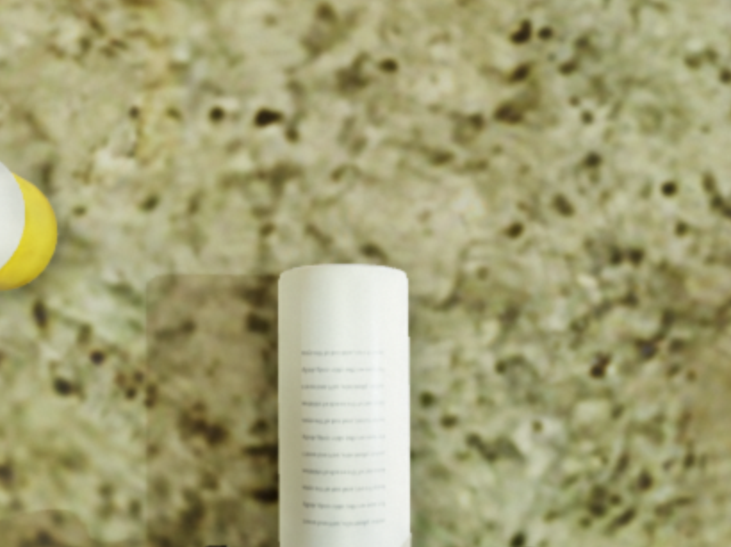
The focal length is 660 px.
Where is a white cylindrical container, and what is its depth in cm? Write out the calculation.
Location: (327, 531)
Edges: (278, 436), (410, 436)
Size in pixels = 410 − 278 = 132 px
Actual size ≈ 3.4 cm
Distance from the camera = focal length × actual size / size in pixels = 660 × 3.4 / 132 = 17.0 cm
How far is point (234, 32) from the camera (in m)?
0.197
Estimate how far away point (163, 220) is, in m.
0.197
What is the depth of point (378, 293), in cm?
16.4
